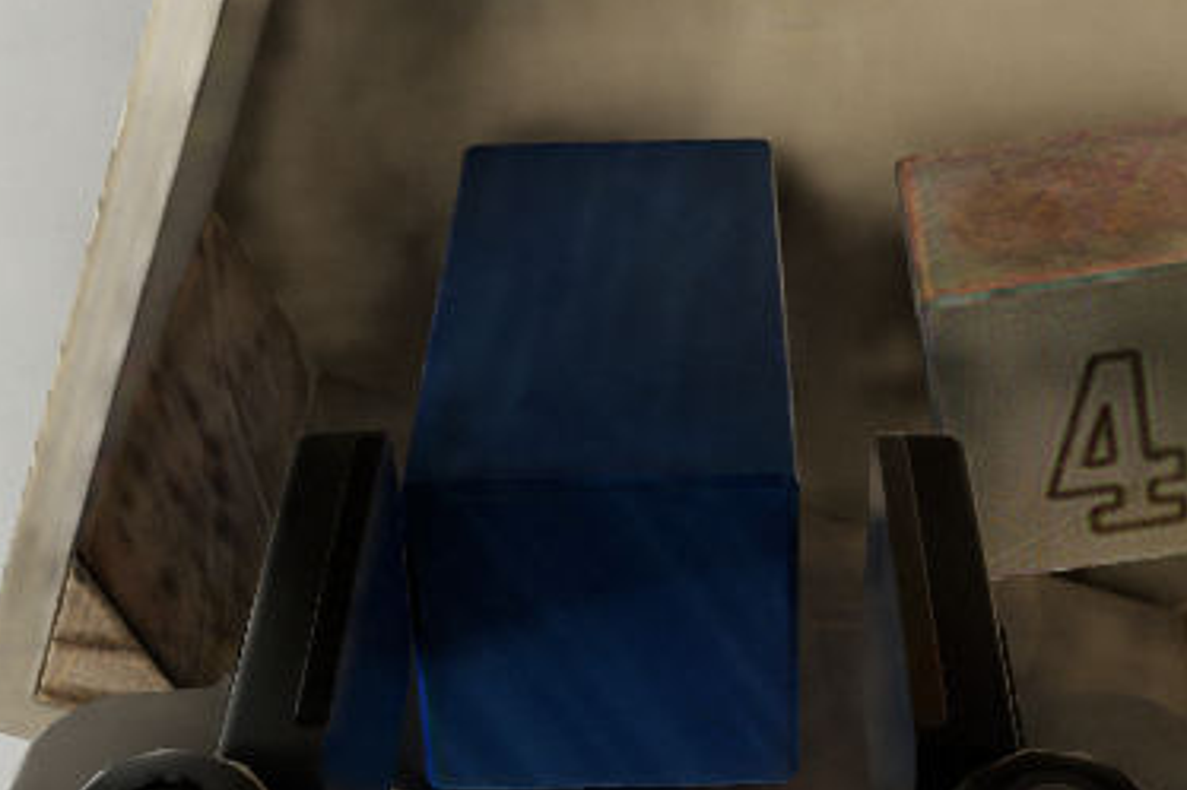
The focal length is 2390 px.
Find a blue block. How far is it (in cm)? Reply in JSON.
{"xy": [553, 382], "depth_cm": 18.2}
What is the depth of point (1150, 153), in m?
0.21
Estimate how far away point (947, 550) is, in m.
0.15
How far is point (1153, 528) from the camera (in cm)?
20.8
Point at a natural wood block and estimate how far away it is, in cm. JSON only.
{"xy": [1125, 353], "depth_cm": 19.9}
